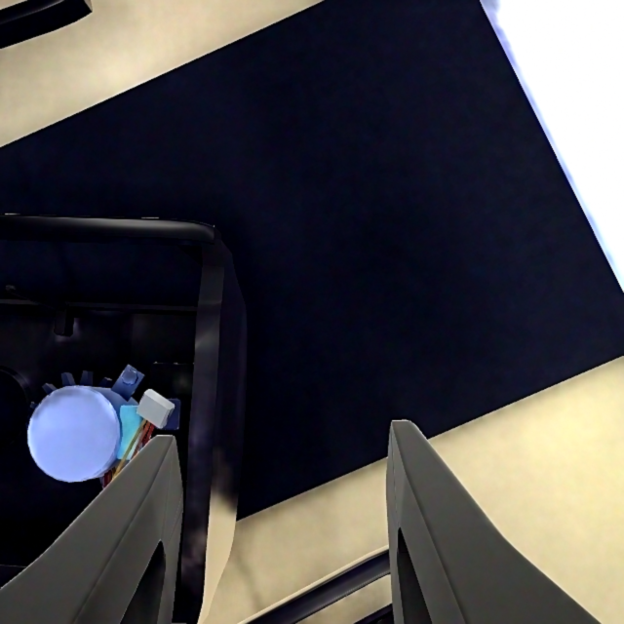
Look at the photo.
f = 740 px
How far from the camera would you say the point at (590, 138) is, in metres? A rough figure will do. Around 0.27m.
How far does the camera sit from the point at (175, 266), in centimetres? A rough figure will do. Around 28cm.
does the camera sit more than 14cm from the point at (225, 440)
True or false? True.
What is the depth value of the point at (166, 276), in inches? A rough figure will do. Around 11in.
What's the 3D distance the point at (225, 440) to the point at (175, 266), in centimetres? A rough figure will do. Around 8cm.
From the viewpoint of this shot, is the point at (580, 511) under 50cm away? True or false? True.
